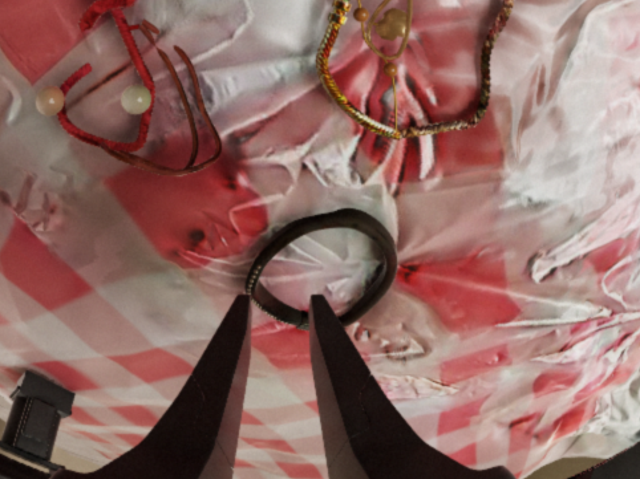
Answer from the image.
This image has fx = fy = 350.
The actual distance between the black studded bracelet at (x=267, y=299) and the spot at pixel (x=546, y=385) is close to 34.3 cm.
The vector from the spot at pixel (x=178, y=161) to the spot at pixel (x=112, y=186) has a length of 3.4 cm.
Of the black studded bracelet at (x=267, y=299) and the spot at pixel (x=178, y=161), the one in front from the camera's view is the spot at pixel (x=178, y=161).
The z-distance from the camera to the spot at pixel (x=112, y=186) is 13.0 cm.
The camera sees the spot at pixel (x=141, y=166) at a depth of 10.1 cm.
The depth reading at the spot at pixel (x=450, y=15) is 9.9 cm.
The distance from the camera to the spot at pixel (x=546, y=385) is 31.9 cm.
